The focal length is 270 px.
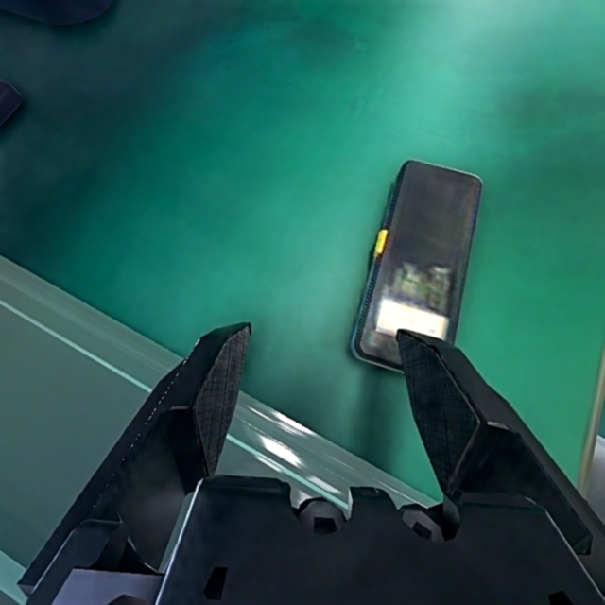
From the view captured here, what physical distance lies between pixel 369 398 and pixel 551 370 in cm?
9.5

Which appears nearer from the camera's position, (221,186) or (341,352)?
(341,352)

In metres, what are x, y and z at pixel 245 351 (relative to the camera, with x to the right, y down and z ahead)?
(-0.021, 0.018, 0.100)

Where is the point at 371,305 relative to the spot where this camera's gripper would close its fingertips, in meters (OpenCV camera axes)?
(0.024, -0.006, 0.025)

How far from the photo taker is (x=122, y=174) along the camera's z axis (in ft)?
0.551

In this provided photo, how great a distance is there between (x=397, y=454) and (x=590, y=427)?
9.6cm

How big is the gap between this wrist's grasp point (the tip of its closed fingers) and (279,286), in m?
0.052

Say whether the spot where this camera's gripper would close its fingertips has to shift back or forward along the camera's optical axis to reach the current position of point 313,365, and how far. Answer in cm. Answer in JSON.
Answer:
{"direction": "forward", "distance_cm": 3.4}

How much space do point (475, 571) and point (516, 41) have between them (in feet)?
0.990

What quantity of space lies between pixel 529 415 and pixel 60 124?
324 millimetres

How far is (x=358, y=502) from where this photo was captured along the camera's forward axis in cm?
2.6

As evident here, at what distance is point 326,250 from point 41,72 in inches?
9.33

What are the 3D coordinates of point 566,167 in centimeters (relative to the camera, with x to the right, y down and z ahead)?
(16.3, -8.3, 16.7)

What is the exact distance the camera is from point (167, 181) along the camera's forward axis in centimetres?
16.7

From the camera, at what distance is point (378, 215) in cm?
16.0

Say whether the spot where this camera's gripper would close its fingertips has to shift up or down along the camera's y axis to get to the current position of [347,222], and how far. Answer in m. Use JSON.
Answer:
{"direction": "up", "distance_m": 0.054}

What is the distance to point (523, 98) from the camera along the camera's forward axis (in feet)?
0.591

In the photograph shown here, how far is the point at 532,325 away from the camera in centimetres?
14.4

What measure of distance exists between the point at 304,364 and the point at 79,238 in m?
0.149

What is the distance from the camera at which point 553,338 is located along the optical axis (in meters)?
0.142

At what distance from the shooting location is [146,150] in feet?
0.564

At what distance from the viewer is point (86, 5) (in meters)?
0.193

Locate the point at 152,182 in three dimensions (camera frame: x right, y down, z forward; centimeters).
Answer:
(-9.2, -7.3, 16.6)

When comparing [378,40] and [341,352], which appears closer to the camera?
[341,352]

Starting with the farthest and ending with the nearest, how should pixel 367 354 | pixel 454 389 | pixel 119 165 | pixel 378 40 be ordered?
pixel 378 40
pixel 119 165
pixel 367 354
pixel 454 389

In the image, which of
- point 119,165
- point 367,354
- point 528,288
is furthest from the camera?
point 119,165
